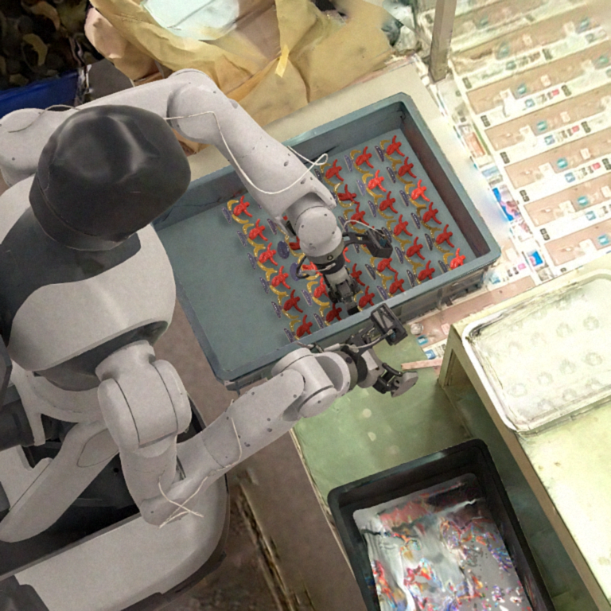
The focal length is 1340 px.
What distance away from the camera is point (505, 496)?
2429 mm

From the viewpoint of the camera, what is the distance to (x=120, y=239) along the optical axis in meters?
1.913

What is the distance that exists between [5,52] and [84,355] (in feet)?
5.914

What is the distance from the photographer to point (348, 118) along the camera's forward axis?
2.716 metres

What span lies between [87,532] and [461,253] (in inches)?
42.66

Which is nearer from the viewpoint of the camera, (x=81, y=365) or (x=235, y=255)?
(x=81, y=365)

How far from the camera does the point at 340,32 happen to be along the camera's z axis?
2827 mm

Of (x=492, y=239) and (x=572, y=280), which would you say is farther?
(x=492, y=239)

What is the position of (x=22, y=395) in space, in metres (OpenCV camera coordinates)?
(-0.513, 0.164, 2.424)

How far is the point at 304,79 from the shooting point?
2.833 meters

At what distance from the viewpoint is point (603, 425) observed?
7.492 feet

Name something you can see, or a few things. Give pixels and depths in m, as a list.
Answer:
- white tray [568,371]: 2.298 m

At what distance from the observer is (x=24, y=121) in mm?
2183

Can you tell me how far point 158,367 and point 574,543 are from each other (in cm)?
74.8

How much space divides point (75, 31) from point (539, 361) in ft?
6.011

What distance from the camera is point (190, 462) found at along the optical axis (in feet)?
7.442

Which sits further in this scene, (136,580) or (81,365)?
(136,580)

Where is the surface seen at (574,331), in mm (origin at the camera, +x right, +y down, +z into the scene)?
(467, 45, 2327)
